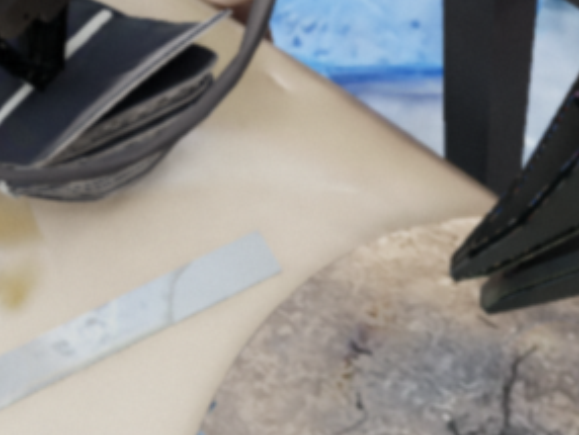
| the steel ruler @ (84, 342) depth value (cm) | 51 |
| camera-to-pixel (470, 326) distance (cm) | 48 |
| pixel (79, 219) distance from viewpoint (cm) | 55 |
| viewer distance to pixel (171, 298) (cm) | 52 |
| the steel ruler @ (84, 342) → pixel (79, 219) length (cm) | 7 |
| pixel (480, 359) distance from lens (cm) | 47 |
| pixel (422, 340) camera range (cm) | 48 |
